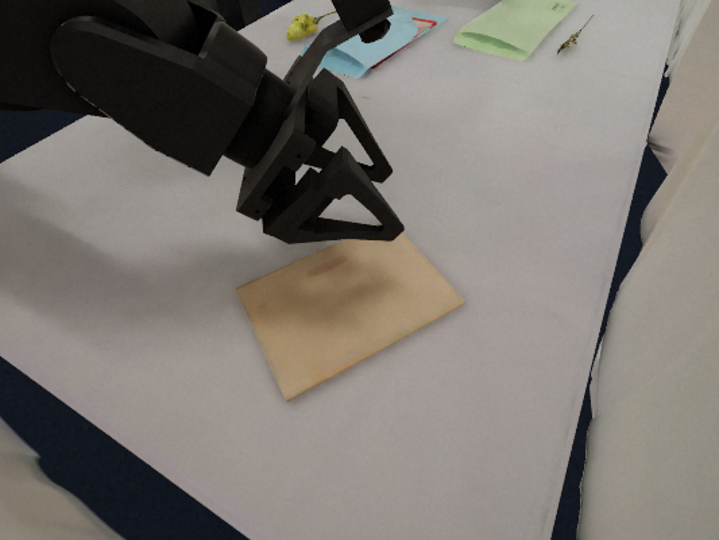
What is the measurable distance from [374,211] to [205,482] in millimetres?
186

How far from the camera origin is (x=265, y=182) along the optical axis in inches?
8.79

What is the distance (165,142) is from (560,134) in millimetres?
383

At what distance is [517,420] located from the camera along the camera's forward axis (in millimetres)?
240

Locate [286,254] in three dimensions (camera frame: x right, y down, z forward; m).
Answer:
(-0.060, -0.013, 0.342)

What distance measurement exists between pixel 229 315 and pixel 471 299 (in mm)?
180

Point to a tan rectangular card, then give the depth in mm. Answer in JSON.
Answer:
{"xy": [300, 324], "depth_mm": 294}

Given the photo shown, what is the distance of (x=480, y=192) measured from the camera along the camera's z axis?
37.2 centimetres

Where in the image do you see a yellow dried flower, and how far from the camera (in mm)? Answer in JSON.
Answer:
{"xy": [300, 24], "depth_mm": 601}

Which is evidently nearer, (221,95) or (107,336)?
(221,95)

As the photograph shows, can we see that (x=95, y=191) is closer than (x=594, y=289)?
No

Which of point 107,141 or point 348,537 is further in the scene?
point 107,141

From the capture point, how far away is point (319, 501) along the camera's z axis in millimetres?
224

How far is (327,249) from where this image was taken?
340mm

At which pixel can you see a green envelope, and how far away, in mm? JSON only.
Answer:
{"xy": [520, 22], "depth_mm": 576}

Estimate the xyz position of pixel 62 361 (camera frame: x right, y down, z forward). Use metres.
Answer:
(-0.206, 0.063, 0.296)

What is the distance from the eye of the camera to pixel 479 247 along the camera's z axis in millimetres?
330

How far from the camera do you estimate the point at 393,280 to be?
0.312 metres

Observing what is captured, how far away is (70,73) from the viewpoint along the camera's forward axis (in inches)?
7.49

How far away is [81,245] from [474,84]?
458 millimetres
